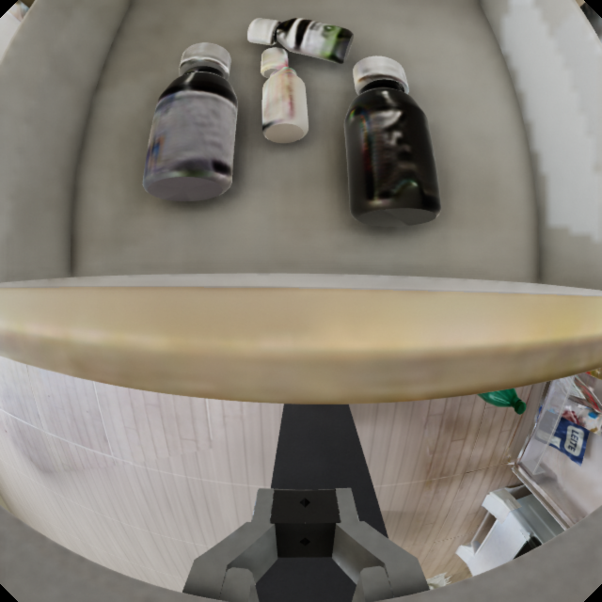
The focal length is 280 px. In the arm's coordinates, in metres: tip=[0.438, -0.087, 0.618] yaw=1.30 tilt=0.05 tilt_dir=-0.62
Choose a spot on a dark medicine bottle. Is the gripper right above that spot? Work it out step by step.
Dark medicine bottle: at (403, 189)
Spot straight below the gripper: (305, 297)
Gap right in the image ~ 0.041 m
Gap up in the image ~ 0.109 m
Image right, in the arm's axes = (cos(yaw), sin(yaw)) = (cos(1.30), sin(1.30)) = (0.267, 0.964)
Image up, in the arm's axes = (-sin(yaw), cos(yaw)) = (-0.964, 0.267)
Move = gap right * image right + gap up * image up = 0.041 * (0.267, 0.964) + 0.109 * (-0.964, 0.267) = (-0.094, 0.069) m
Target = tip + move = (0.438, -0.087) + (-0.094, 0.069) = (0.344, -0.018) m
Length of the move = sqrt((-0.094)**2 + 0.069**2) = 0.117 m
Lined up (within 0.02 m)? 0.117 >= 0.02, so no
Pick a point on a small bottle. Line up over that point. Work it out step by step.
Small bottle: at (292, 35)
Spot straight below the gripper: (305, 297)
Gap right in the image ~ -0.007 m
Gap up in the image ~ 0.215 m
Image right, in the arm's axes = (cos(yaw), sin(yaw)) = (cos(1.30), sin(1.30)) = (0.267, 0.964)
Image up, in the arm's axes = (-sin(yaw), cos(yaw)) = (-0.964, 0.267)
Move = gap right * image right + gap up * image up = -0.007 * (0.267, 0.964) + 0.215 * (-0.964, 0.267) = (-0.209, 0.051) m
Target = tip + move = (0.438, -0.087) + (-0.209, 0.051) = (0.229, -0.036) m
Length of the move = sqrt((-0.209)**2 + 0.051**2) = 0.215 m
Already lined up (within 0.02 m)? 0.215 >= 0.02, so no
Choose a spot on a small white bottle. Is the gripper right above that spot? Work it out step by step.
Small white bottle: at (283, 102)
Spot straight below the gripper: (305, 297)
Gap right in the image ~ -0.011 m
Gap up in the image ~ 0.164 m
Image right, in the arm's axes = (cos(yaw), sin(yaw)) = (cos(1.30), sin(1.30)) = (0.267, 0.964)
Image up, in the arm's axes = (-sin(yaw), cos(yaw)) = (-0.964, 0.267)
Move = gap right * image right + gap up * image up = -0.011 * (0.267, 0.964) + 0.164 * (-0.964, 0.267) = (-0.161, 0.033) m
Target = tip + move = (0.438, -0.087) + (-0.161, 0.033) = (0.277, -0.054) m
Length of the move = sqrt((-0.161)**2 + 0.033**2) = 0.164 m
Lined up (within 0.02 m)? 0.164 >= 0.02, so no
